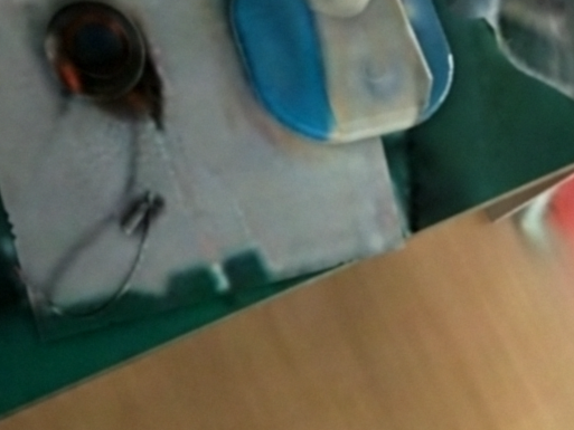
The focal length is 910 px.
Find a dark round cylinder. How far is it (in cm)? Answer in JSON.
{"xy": [99, 63], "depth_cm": 55.3}
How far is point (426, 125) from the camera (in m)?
0.645
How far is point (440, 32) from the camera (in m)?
0.648
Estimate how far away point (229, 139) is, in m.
0.588
